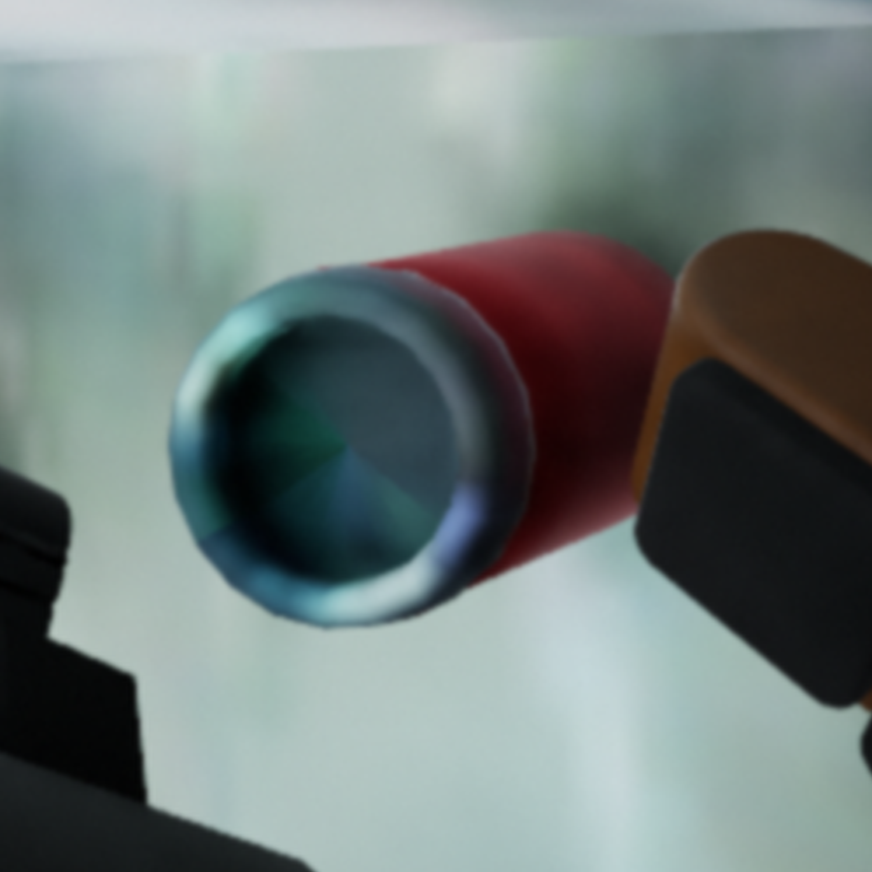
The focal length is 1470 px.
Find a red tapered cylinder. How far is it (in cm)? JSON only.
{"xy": [316, 390], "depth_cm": 12.7}
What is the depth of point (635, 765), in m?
0.207
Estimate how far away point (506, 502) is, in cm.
11.9
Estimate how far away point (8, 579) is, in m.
0.129
